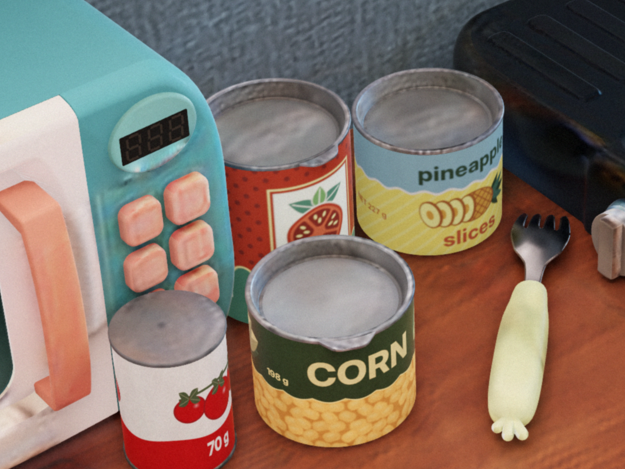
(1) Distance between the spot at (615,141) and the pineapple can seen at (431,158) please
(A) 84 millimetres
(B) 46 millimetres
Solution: (A) 84 millimetres
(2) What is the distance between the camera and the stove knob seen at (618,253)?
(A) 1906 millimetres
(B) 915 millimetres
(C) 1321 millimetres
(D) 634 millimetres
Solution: (B) 915 millimetres
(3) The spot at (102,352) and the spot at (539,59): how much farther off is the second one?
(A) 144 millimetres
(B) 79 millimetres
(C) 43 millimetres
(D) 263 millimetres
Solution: (A) 144 millimetres
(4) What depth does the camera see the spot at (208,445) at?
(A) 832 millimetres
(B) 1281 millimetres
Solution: (A) 832 millimetres
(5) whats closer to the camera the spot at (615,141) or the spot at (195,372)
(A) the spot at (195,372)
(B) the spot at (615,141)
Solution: (A) the spot at (195,372)
